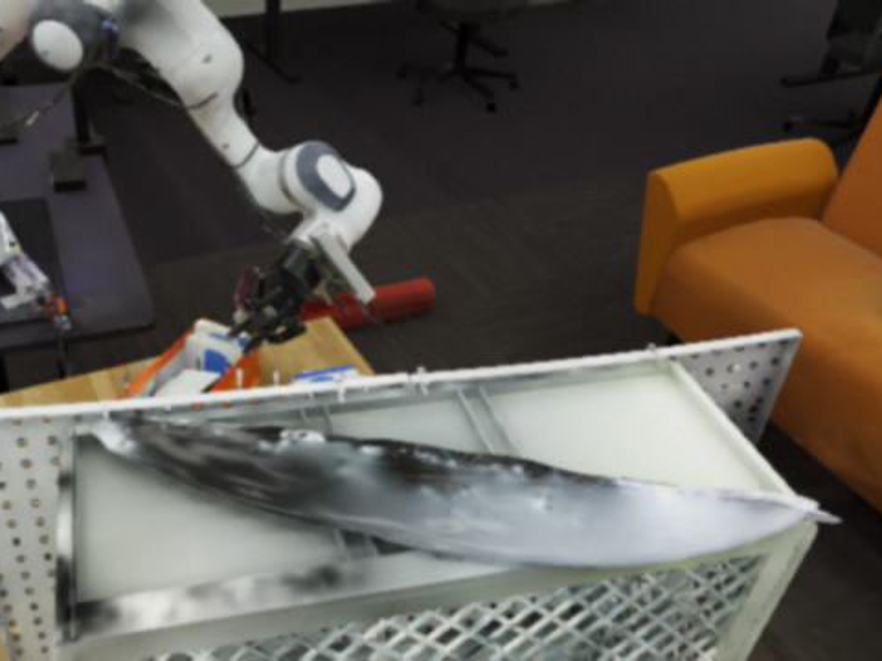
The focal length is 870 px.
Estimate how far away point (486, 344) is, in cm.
275.8
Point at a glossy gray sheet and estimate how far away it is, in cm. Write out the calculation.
Location: (541, 502)
Edge pixels: (123, 456), (751, 543)
Size in pixels = √((751 − 123)² + (543 − 456)²) = 634 px
Real size ≈ 47.8 cm
Distance = focal length × real size / size in pixels = 870 × 47.8 / 634 = 65.6 cm
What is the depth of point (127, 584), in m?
0.616
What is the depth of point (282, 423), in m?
0.758
